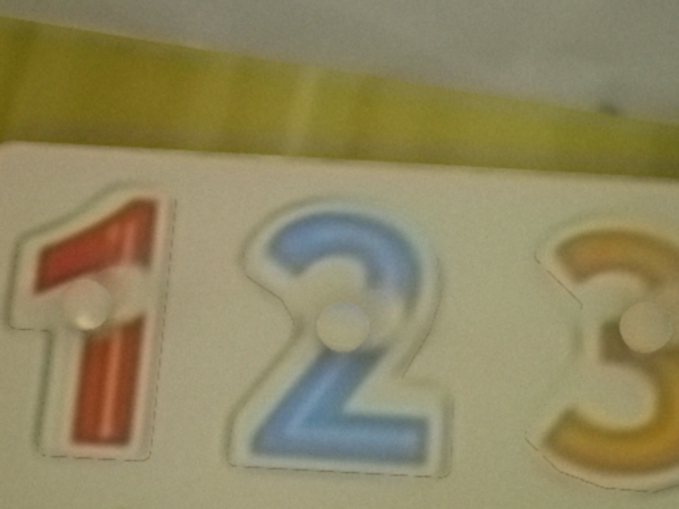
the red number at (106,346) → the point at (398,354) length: 6.0 cm
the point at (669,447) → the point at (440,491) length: 4.7 cm
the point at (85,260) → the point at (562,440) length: 10.7 cm
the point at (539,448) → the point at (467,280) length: 4.1 cm
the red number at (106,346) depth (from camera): 48.6 cm
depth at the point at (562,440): 47.6 cm
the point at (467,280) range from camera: 49.4 cm
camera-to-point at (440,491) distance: 47.1 cm
